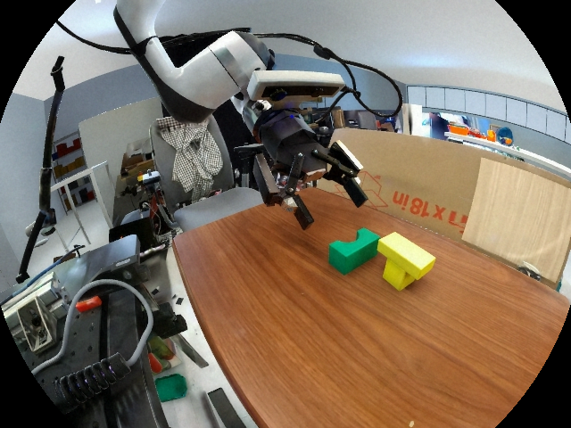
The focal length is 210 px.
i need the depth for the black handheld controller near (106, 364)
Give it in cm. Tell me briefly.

Roughly 7.7 centimetres from the viewpoint.

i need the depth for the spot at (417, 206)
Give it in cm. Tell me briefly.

Roughly 33.7 centimetres from the viewpoint.

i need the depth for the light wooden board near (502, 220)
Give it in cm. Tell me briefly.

Roughly 20.3 centimetres from the viewpoint.

